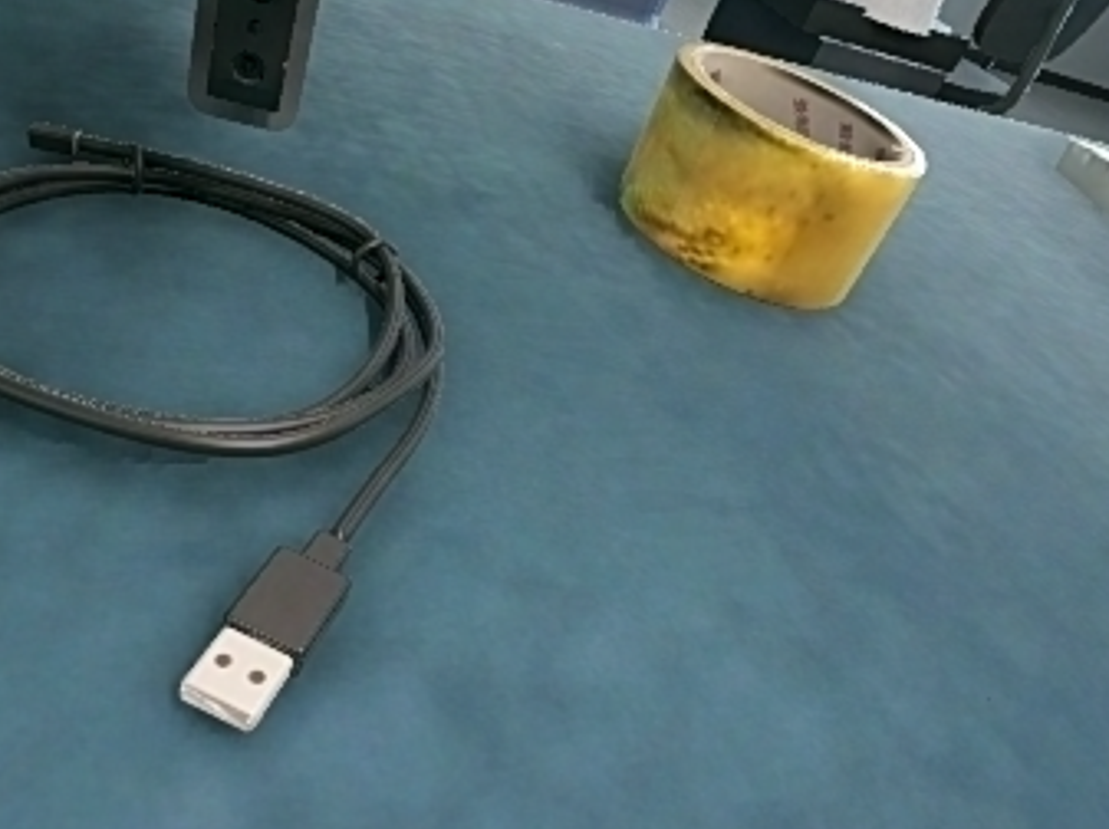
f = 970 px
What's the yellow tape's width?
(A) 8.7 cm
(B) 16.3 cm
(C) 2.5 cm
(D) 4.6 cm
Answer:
A
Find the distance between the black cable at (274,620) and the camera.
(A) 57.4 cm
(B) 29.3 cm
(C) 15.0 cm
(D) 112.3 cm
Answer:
C
